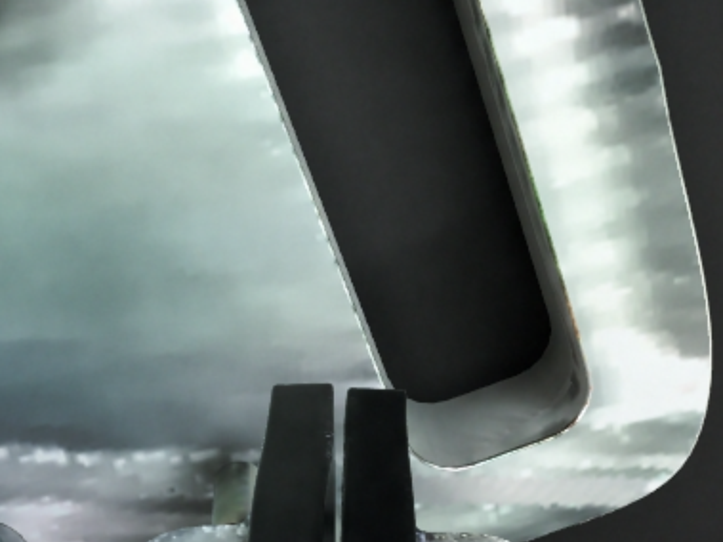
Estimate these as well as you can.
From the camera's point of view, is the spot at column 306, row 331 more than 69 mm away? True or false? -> true
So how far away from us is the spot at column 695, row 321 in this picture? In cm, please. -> I'd say 15.6 cm.
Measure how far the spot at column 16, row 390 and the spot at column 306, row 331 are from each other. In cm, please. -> About 4.0 cm, straight-line.
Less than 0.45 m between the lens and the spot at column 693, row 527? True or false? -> true
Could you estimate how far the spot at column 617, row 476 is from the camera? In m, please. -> It's roughly 0.164 m from the lens.
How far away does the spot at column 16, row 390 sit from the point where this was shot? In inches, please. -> I'd estimate 5.8 in.
